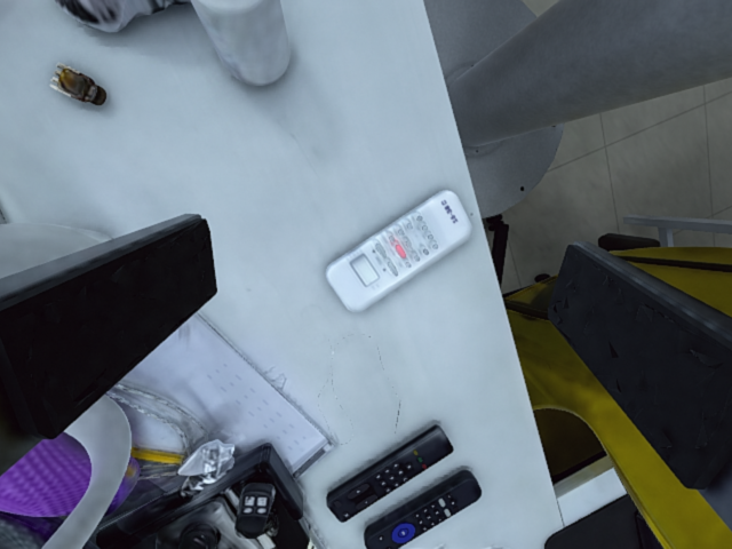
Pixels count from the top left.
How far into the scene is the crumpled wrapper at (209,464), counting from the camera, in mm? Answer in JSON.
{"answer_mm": 270}
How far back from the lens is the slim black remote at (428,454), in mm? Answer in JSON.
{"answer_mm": 349}
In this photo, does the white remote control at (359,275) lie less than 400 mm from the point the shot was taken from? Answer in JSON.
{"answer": true}
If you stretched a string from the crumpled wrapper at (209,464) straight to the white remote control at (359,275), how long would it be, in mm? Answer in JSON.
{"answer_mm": 191}
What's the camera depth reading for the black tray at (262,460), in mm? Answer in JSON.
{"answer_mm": 306}
